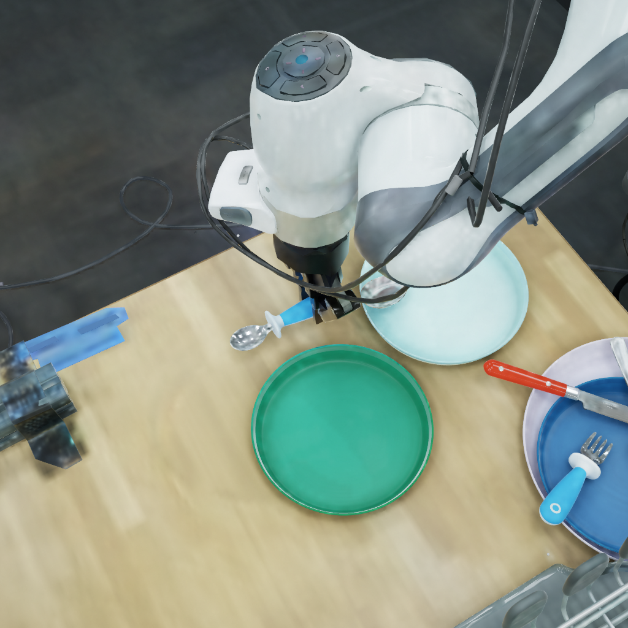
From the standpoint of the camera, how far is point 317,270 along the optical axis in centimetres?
78.6

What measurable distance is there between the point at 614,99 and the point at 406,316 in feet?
1.501

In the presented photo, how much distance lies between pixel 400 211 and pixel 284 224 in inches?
6.29

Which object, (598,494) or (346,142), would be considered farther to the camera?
(598,494)

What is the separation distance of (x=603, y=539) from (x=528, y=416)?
13.7 centimetres

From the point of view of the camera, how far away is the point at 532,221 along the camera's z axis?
575 mm

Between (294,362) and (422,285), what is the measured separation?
0.294 m

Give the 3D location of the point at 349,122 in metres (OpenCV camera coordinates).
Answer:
(0.026, -0.141, 0.623)

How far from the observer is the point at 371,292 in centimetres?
94.1

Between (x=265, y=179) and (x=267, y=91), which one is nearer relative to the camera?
(x=267, y=91)

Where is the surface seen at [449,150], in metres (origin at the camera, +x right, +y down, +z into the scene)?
(0.096, -0.117, 0.605)

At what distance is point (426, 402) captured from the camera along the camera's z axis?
0.868 metres

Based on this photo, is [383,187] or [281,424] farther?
[281,424]

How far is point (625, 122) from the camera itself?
52.0 centimetres

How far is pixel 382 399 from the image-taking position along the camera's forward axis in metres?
0.890

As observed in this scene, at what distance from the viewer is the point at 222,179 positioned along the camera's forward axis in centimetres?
74.7

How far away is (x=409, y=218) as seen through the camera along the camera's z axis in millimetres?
580
